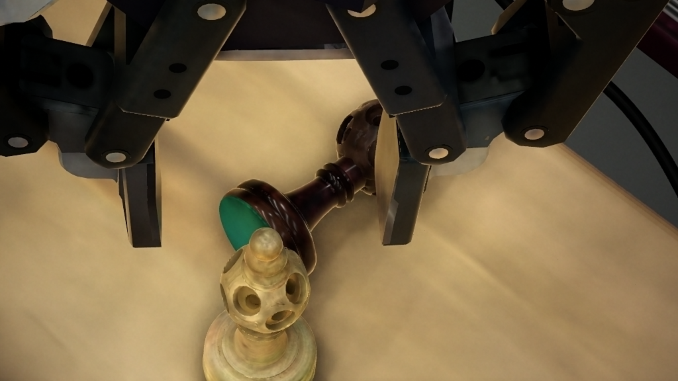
closer to camera (point (344, 325) vs point (599, 76)): Point (599, 76).
depth reading for point (83, 363): 47.6 centimetres.
point (192, 48) camera distance: 31.9 centimetres.
distance camera to point (153, 40): 31.9 centimetres.
Euclidean distance point (599, 76) to point (153, 40): 8.4 centimetres.
